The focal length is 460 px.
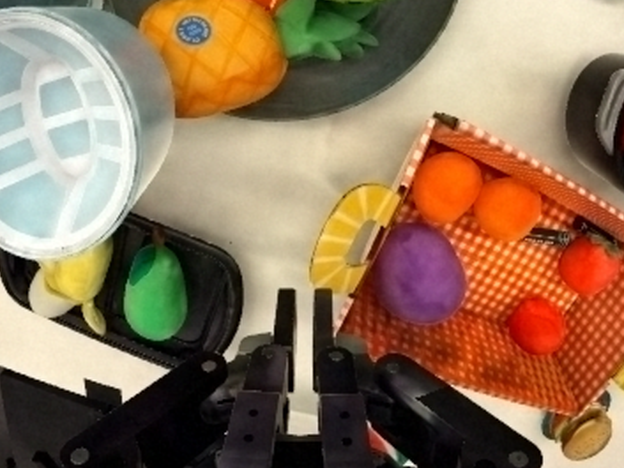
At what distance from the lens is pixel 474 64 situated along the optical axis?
0.33m

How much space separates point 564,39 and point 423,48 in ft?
0.43

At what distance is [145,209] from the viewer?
38.6 cm

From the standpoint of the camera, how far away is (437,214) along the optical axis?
32.6cm

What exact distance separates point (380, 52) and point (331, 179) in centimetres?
11.0

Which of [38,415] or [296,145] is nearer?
[296,145]

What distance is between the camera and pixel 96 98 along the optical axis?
18.2 cm

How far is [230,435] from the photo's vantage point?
0.10m

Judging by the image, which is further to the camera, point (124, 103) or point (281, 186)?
point (281, 186)

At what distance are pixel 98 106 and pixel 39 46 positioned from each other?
42mm

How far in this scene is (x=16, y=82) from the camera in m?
0.18

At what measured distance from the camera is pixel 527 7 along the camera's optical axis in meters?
0.30

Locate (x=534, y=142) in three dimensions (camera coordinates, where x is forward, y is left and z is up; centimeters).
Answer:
(34.8, -18.6, 7.9)

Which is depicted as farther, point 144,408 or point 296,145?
point 296,145

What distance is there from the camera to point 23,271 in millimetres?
412

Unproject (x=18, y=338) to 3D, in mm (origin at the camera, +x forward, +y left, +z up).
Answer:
(461, 352, -120)

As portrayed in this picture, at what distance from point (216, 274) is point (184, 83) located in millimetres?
208
